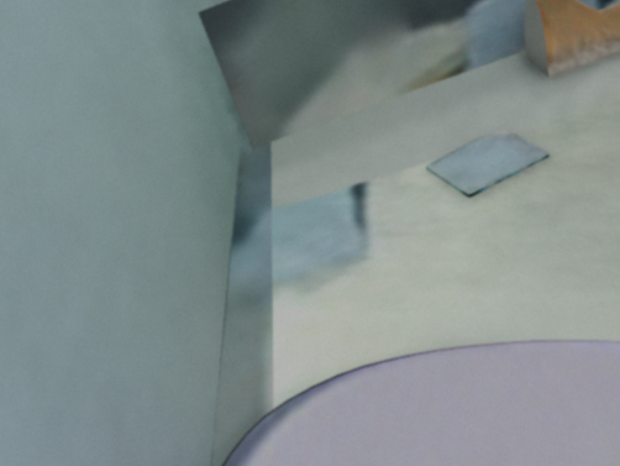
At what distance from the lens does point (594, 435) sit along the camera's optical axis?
0.159 meters

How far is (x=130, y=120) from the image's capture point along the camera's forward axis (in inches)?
12.04

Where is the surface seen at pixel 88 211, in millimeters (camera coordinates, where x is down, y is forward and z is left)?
(-10, 235, 102)

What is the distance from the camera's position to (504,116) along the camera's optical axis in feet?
1.408

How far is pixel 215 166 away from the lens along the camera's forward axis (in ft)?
1.468

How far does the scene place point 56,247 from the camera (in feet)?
0.674

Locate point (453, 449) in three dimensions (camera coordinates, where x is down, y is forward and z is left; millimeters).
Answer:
(70, 170, -47)

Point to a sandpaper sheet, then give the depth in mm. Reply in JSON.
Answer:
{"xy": [476, 172], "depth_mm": 383}

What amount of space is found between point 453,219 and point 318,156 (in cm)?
16.7

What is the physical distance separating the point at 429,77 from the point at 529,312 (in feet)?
0.993

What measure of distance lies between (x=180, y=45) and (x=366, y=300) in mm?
289

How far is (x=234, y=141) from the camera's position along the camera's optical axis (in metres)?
0.537

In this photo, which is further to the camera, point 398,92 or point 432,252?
point 398,92

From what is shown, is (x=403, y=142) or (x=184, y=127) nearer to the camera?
(x=184, y=127)

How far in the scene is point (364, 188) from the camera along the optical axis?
419 millimetres

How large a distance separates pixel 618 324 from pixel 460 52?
32.9cm

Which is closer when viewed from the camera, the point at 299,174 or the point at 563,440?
the point at 563,440

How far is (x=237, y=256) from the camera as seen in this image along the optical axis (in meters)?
0.409
